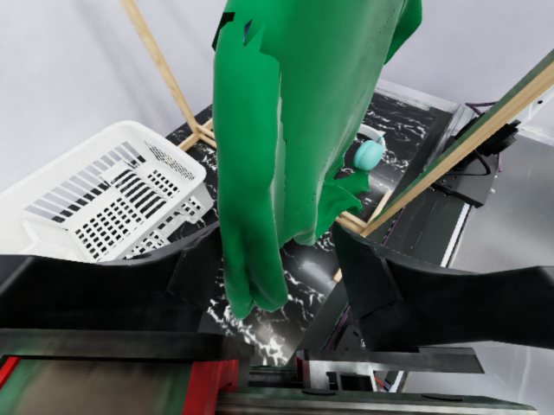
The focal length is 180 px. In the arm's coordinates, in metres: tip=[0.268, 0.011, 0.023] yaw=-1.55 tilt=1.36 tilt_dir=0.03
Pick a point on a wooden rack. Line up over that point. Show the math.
Wooden rack: pixel (495, 114)
Going straight down, the gripper lands at: (282, 242)
Gap right in the picture ≈ 0.181 m
Gap up in the picture ≈ 0.089 m
Picture right, in the arm's axes = (cos(yaw), sin(yaw)) = (cos(-1.55), sin(-1.55)) = (0.021, -1.000)
Picture up, in the arm's axes = (-sin(yaw), cos(yaw)) = (1.000, 0.021)
Move = gap right × picture right + gap up × picture up = 0.181 × (0.021, -1.000) + 0.089 × (1.000, 0.021) = (0.093, -0.179) m
Target = tip + move = (0.268, 0.011) + (0.093, -0.179) = (0.361, -0.168) m
Distance to move = √(0.093² + (-0.179)²) = 0.202 m
Already lined up (within 0.02 m)? 0.202 ≥ 0.02, so no
